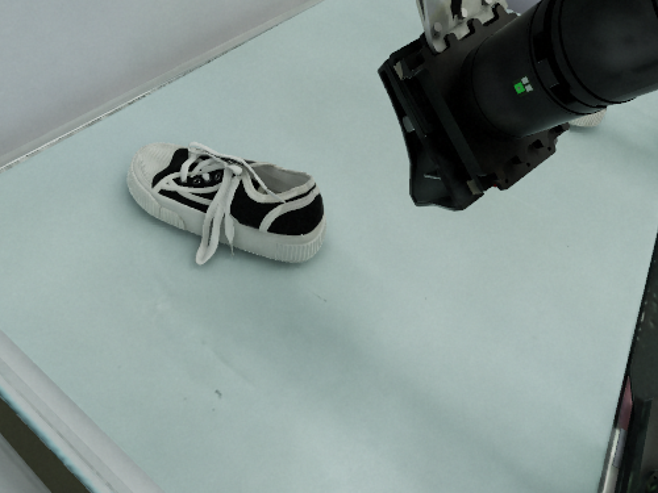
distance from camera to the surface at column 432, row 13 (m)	0.210
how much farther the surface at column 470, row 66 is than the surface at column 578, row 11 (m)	0.056
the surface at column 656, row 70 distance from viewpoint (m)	0.145
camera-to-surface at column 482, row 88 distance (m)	0.202
